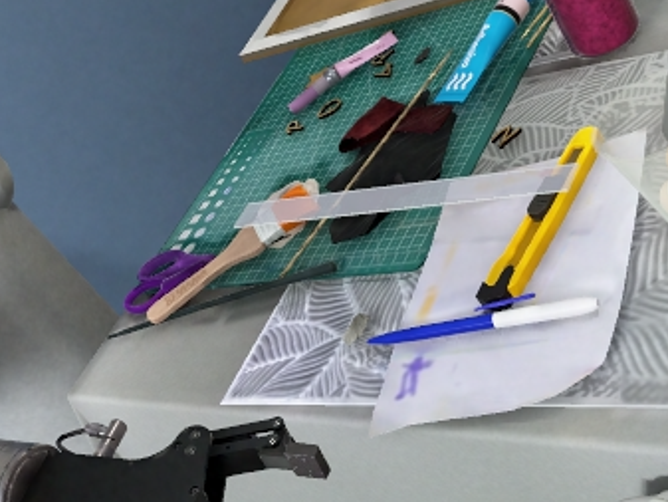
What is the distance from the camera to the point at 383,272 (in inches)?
35.65

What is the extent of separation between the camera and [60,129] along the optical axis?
1695mm

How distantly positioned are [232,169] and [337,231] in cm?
20.5

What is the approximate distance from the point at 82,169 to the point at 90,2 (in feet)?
0.730

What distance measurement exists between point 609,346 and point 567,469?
0.072 meters

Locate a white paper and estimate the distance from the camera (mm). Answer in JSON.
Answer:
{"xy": [575, 258], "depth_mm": 796}

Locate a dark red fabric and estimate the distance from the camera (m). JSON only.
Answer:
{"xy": [371, 129], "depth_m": 1.023}

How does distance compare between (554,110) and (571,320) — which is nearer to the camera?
(571,320)

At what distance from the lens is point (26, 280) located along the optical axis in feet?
3.668

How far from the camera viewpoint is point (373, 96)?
110.1cm

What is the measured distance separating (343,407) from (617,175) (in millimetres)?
225

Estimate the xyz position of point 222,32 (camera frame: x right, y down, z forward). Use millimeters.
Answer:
(-161, -315, 1910)

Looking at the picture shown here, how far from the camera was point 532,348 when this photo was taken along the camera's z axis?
0.759m

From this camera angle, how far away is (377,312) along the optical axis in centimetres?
87.8

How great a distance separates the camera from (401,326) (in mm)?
843

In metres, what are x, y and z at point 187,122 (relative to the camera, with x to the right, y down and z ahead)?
(-0.205, -0.180, 1.851)

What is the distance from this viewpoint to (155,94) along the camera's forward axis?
71.34 inches

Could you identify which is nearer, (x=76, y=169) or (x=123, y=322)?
(x=123, y=322)

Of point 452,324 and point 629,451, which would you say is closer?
point 629,451
